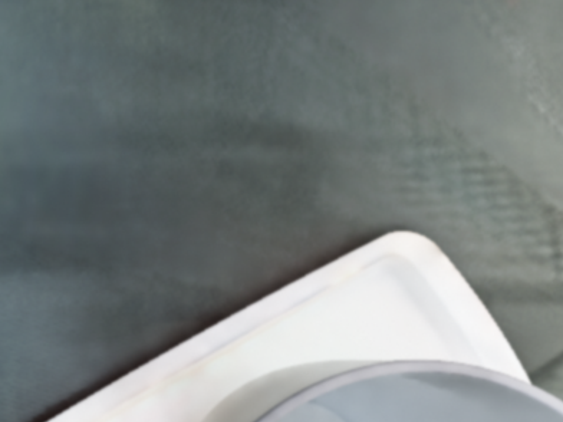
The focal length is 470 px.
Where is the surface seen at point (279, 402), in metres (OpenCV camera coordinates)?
(-0.001, 0.042, 0.100)

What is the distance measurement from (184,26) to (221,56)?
0.024 m

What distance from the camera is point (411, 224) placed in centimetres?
24.6

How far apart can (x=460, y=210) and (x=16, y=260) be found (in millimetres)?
213

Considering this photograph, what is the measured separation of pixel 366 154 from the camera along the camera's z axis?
0.814ft

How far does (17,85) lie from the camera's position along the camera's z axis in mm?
207

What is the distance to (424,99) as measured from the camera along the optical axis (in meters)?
0.264

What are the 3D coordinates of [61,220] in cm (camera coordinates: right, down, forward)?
(-10.1, 0.4, 19.9)

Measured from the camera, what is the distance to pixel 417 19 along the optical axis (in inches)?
10.77

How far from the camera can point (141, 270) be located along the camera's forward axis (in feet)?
0.668

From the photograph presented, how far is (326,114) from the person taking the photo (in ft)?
0.811

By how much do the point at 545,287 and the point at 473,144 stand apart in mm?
78

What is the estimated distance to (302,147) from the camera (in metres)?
0.239

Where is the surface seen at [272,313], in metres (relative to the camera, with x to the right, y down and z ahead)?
(-0.006, 0.045, 0.204)

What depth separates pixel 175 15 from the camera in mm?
237

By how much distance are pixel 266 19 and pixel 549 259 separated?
0.183m

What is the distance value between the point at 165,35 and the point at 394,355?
0.614 feet

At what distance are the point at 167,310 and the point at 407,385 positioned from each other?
0.335 feet
